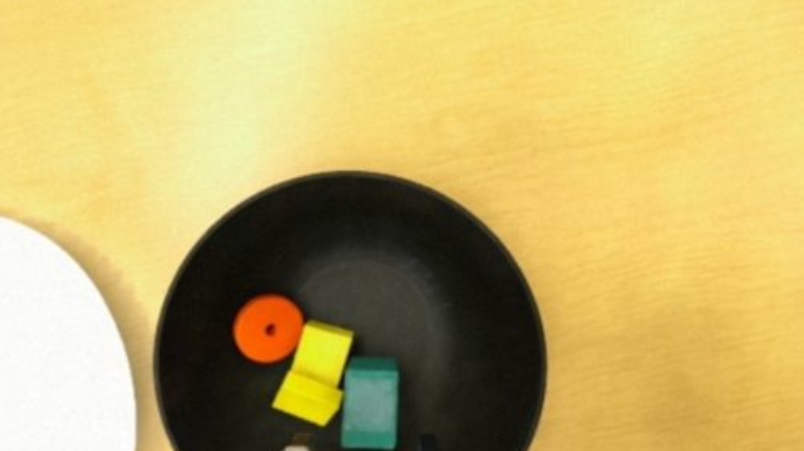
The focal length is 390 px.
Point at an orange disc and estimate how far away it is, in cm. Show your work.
Pixel: (287, 337)
Edges: (244, 352), (293, 303)
Size in pixels = sqrt((293 - 244)**2 + (352 - 303)**2) = 69 px
Real size ~ 3.6 cm
Distance from the camera = focal length * real size / size in pixels = 390 * 3.6 / 69 = 20.3 cm
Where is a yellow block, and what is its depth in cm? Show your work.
Pixel: (326, 347)
Edges: (298, 345), (346, 360)
Size in pixels = sqrt((346 - 298)**2 + (360 - 345)**2) = 50 px
Real size ~ 2.8 cm
Distance from the camera = focal length * real size / size in pixels = 390 * 2.8 / 50 = 21.8 cm
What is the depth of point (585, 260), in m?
0.233
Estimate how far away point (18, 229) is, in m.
0.218
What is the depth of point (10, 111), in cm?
23.0
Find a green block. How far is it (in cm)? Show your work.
Pixel: (379, 395)
Edges: (368, 447), (372, 357)
Size in pixels = sqrt((372 - 368)**2 + (447 - 357)**2) = 90 px
Real size ~ 4.6 cm
Distance from the camera = focal length * real size / size in pixels = 390 * 4.6 / 90 = 19.9 cm
